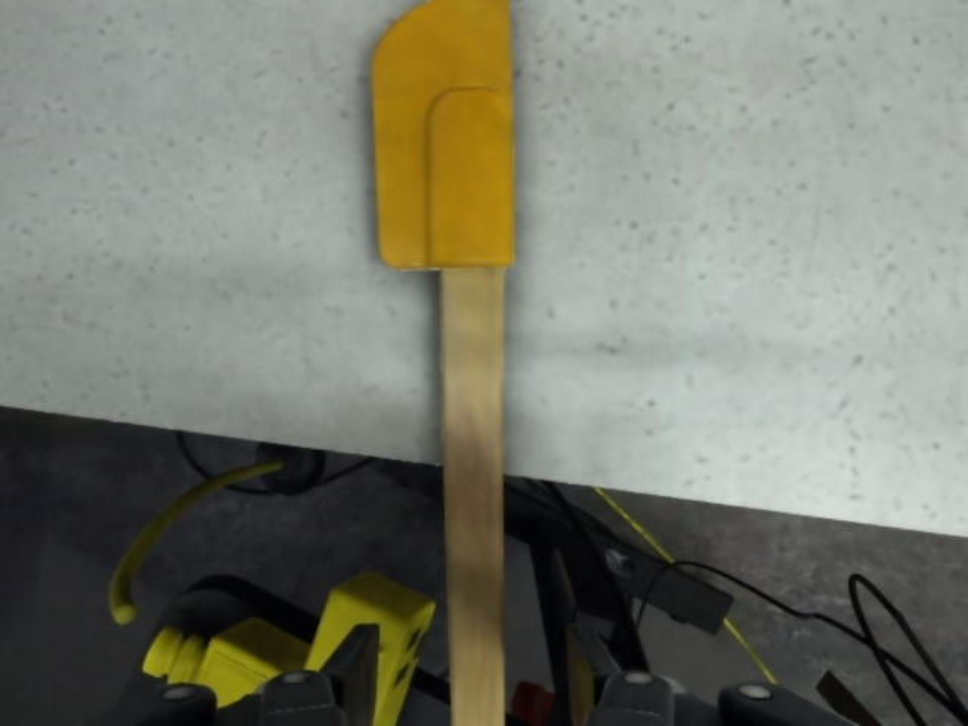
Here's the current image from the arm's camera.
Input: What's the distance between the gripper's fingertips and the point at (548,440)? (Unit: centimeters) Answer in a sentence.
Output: The gap is 6 centimetres.
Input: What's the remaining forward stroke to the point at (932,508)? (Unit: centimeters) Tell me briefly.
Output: 1 centimetre forward.
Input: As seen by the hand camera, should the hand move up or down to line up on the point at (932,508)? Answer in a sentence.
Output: Camera frame says up.
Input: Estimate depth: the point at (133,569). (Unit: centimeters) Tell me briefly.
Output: Close to 27 centimetres.
